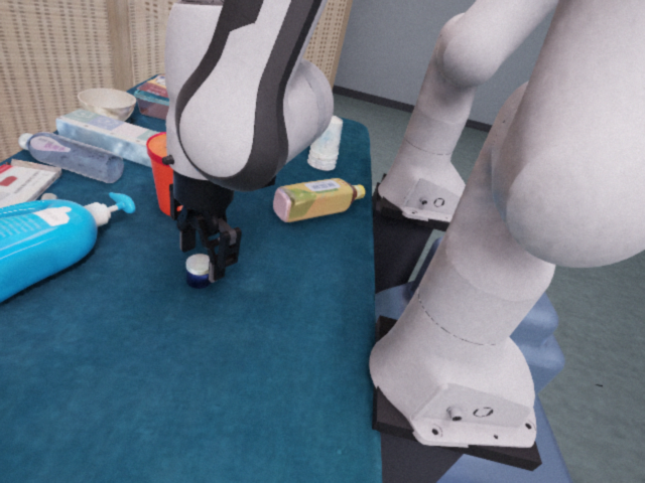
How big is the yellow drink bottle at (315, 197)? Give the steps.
Actual size ≈ 18.3 cm
Edges: (273, 206), (356, 190)
Size in pixels = sqrt((356 - 273)^2 + (206 - 190)^2) = 85 px
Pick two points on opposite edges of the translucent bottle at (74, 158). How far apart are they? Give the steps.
Actual size ≈ 5.7 cm
Edges: (70, 170), (80, 141)
Size in pixels = sqrt((80 - 70)^2 + (170 - 141)^2) = 31 px
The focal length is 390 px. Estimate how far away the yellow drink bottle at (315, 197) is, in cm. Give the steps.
Distance from the camera = focal length * actual size / size in pixels = 390 * 18.3 / 85 = 84.0 cm
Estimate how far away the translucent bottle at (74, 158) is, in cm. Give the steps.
Distance from the camera = focal length * actual size / size in pixels = 390 * 5.7 / 31 = 71.7 cm
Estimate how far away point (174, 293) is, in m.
0.56
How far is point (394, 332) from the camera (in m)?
0.49
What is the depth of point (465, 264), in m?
0.37
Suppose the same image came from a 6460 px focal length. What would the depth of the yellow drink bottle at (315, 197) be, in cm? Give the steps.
Distance from the camera = focal length * actual size / size in pixels = 6460 * 18.3 / 85 = 1390.8 cm
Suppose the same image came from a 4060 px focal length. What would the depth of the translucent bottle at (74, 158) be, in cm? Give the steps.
Distance from the camera = focal length * actual size / size in pixels = 4060 * 5.7 / 31 = 746.5 cm
